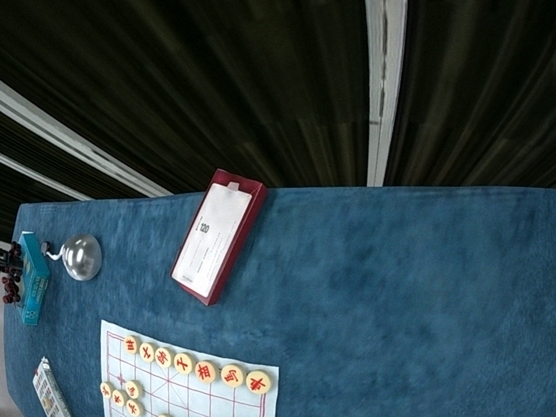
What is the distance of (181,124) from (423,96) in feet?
1.008

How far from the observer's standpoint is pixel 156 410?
233 millimetres

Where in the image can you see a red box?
(210,263)

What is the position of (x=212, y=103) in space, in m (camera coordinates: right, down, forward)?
(-0.077, -0.124, 0.287)

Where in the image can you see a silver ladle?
(77, 259)

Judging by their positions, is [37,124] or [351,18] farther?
[37,124]

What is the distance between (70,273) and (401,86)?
521mm

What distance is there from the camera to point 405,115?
1.031ft

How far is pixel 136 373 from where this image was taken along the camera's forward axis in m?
0.256

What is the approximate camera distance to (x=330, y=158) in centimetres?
44.4

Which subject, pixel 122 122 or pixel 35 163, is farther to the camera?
pixel 35 163

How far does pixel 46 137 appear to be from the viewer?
26.0 cm

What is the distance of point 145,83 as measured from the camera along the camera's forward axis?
0.779ft

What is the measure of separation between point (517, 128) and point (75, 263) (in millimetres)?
635

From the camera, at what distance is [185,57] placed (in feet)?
0.710

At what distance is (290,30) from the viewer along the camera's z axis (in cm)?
20.4

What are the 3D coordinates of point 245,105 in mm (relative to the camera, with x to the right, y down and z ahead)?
(-40, -124, 299)

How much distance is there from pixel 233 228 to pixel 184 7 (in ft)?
0.696

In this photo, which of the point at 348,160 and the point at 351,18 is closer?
the point at 351,18

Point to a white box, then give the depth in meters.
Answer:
(44,372), 0.286 meters
